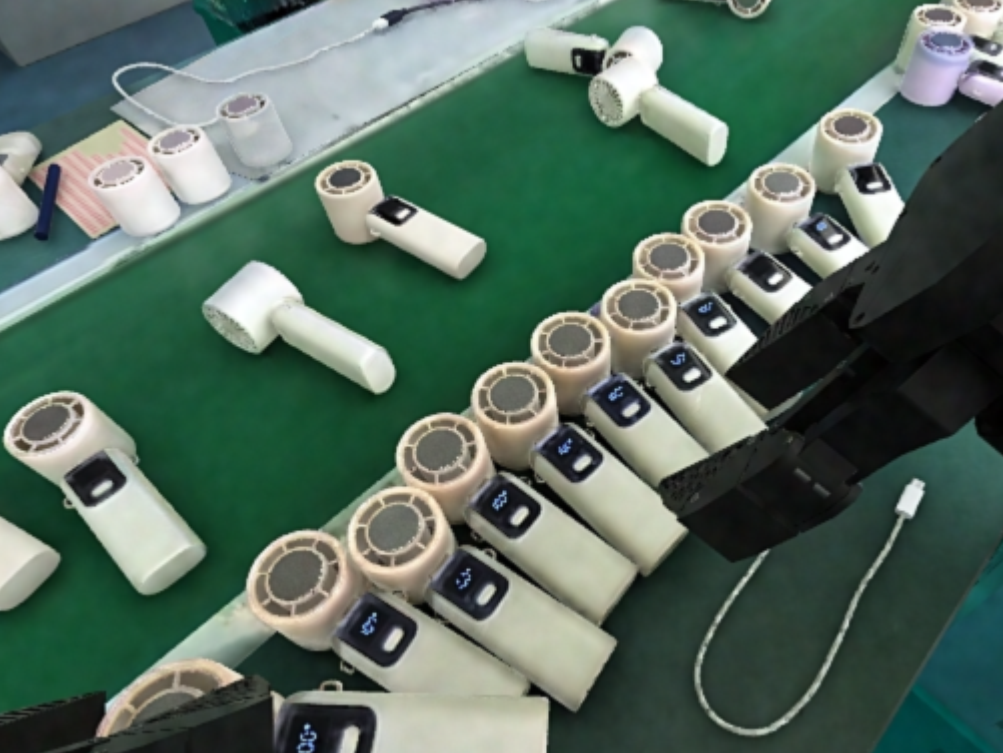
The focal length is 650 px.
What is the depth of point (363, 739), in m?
0.25
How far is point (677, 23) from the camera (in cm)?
85.4
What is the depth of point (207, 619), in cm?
41.7
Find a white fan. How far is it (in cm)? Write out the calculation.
Location: (619, 103)
Endpoints: (601, 72), (715, 163)
Span in the image = sqrt((715 - 601)^2 + (163 - 72)^2) = 146 px
Actual span: about 15.5 cm
Distance from the camera = focal length * actual span / span in the image = 650 * 15.5 / 146 = 69.0 cm
